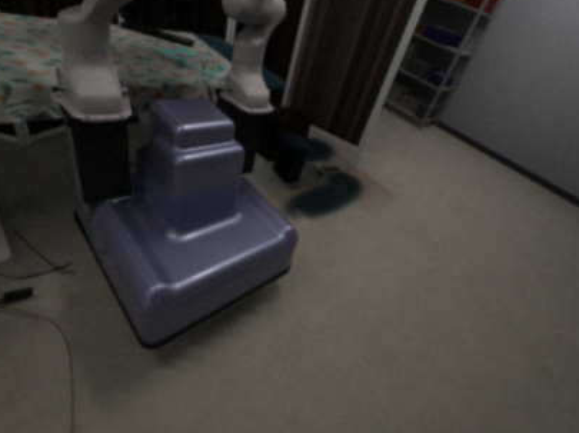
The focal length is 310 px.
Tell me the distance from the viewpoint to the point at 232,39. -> 2.09 metres
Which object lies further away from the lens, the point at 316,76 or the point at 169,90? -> the point at 316,76
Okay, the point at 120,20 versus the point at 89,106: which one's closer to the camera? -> the point at 89,106
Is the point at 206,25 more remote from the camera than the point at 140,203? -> yes
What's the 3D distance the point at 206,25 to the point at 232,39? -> 0.18 metres
